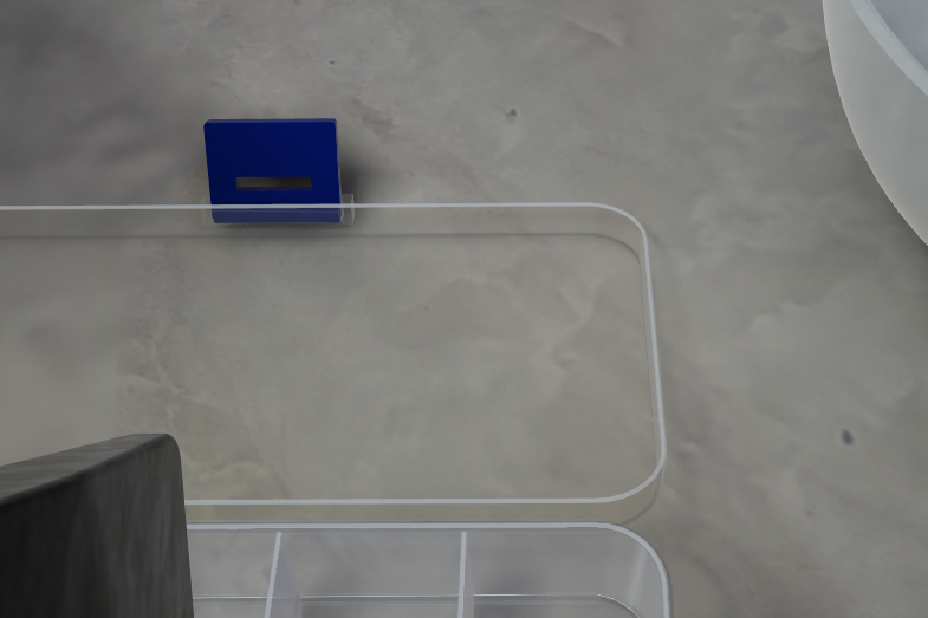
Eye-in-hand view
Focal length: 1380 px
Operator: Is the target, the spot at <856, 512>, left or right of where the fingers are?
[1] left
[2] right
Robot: 2
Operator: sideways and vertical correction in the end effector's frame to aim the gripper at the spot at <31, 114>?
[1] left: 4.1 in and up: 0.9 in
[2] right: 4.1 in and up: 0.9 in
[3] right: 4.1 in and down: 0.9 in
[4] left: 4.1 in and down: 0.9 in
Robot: 4
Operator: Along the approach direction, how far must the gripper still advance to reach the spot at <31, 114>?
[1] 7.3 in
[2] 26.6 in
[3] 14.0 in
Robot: 1
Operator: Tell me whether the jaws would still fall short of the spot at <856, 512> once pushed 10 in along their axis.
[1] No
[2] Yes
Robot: 1
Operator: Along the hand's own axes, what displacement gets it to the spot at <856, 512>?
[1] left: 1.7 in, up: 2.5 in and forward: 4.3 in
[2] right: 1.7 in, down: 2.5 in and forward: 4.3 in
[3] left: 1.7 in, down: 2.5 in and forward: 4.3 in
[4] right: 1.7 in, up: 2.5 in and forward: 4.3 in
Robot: 2
